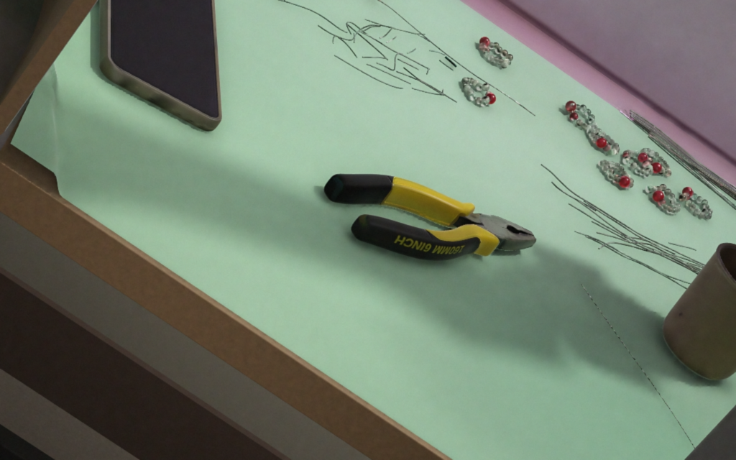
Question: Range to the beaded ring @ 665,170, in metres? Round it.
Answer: 1.8

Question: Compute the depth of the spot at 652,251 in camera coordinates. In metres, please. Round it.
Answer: 1.7

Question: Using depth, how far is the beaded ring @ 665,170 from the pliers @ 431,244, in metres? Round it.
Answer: 0.4

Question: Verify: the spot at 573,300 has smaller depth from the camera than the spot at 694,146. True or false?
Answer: true

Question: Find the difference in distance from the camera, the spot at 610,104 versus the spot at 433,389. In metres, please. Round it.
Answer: 0.5

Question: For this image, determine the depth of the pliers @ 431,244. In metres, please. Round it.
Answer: 1.5

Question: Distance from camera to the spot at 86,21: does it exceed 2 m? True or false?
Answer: false

